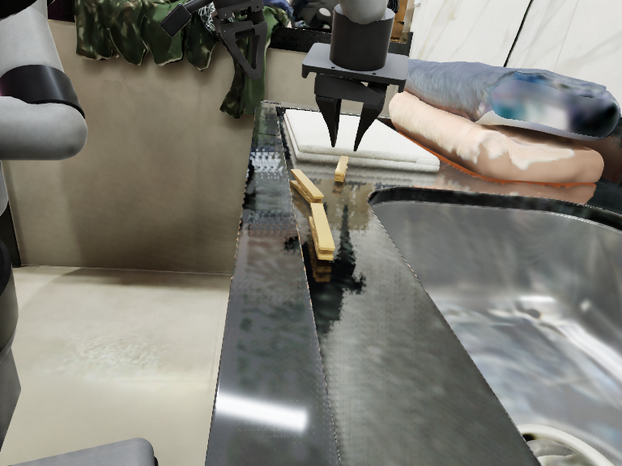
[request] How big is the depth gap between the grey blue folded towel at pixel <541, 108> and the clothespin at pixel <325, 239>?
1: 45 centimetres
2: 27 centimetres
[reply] 2
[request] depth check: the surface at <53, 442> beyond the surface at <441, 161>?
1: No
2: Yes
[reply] 2
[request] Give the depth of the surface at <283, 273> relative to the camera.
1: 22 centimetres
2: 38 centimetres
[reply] 1
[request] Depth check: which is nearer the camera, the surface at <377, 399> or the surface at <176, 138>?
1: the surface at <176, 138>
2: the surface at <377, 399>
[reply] 2
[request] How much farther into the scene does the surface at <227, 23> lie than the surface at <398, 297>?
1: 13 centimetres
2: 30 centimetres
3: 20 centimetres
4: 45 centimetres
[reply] 2
